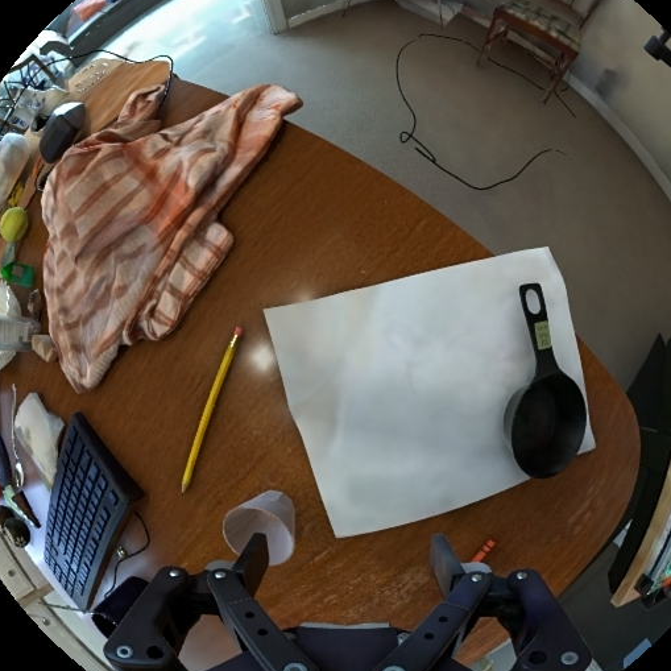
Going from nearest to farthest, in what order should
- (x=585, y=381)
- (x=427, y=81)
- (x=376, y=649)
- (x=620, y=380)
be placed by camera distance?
1. (x=376, y=649)
2. (x=585, y=381)
3. (x=620, y=380)
4. (x=427, y=81)

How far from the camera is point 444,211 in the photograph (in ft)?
3.43

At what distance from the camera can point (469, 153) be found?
41.32 inches

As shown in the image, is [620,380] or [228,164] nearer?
[228,164]

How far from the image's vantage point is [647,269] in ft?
3.00

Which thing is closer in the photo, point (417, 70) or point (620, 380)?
point (620, 380)

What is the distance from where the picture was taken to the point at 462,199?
104.1 centimetres

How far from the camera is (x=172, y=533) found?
251mm

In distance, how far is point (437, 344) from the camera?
0.788ft

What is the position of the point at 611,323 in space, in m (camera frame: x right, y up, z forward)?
(1.236, 0.048, 0.934)

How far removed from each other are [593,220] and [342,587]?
64.70 inches

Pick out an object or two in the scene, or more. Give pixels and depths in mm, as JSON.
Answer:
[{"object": "wooden chair", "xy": [563, 70], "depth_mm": 743}, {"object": "striped cloth", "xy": [114, 186], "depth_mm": 204}, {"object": "black measuring cup", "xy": [560, 422], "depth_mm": 213}, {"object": "black keyboard", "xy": [82, 475], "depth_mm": 241}, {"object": "yellow pencil", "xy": [198, 438], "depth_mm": 248}]

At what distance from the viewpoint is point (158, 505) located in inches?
10.03

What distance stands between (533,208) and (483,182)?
25.3cm

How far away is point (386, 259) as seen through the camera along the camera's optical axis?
251mm

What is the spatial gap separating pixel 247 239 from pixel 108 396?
0.24 meters

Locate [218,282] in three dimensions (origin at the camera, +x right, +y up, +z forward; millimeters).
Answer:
(-111, 49, 264)

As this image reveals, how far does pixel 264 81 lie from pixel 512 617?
193.9 centimetres
